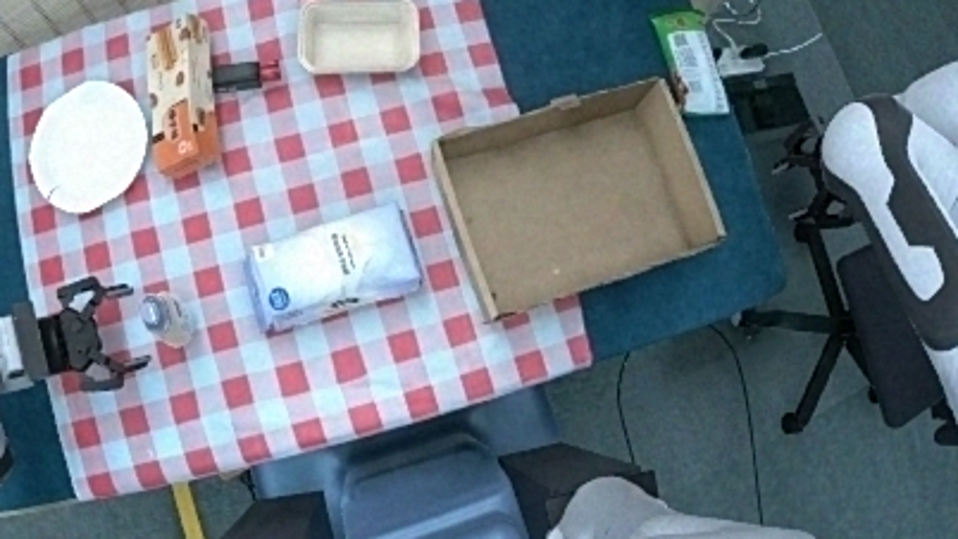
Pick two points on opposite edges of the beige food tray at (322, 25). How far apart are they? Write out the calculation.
Real span ≈ 18.3 cm
Edges: (298, 35), (418, 35)
Apparent span = 418 - 298 = 120 px
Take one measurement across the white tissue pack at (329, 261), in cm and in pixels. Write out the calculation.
Real span ≈ 11.6 cm
Edges: (318, 224), (343, 309)
Apparent span = sqrt((343 - 318)^2 + (309 - 224)^2) = 89 px
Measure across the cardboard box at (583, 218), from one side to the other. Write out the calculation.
Real span ≈ 27.3 cm
Edges: (547, 107), (605, 283)
Apparent span = sqrt((605 - 547)^2 + (283 - 107)^2) = 185 px
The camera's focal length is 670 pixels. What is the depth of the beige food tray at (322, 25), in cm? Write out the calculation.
Distance from the camera = focal length * real span / apparent span = 670 * 18.3 / 120 = 102.2 cm
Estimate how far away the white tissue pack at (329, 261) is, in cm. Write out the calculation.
Distance from the camera = focal length * real span / apparent span = 670 * 11.6 / 89 = 87.3 cm
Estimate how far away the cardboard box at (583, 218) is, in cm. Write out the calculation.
Distance from the camera = focal length * real span / apparent span = 670 * 27.3 / 185 = 98.9 cm
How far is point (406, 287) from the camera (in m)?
0.872
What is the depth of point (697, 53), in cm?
107.7
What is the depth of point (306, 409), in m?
0.870
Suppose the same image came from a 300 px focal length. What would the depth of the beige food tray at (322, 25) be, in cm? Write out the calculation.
Distance from the camera = focal length * real span / apparent span = 300 * 18.3 / 120 = 45.8 cm
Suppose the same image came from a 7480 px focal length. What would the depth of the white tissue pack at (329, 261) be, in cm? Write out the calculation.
Distance from the camera = focal length * real span / apparent span = 7480 * 11.6 / 89 = 974.9 cm
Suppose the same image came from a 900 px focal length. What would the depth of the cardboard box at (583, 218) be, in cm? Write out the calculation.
Distance from the camera = focal length * real span / apparent span = 900 * 27.3 / 185 = 132.8 cm
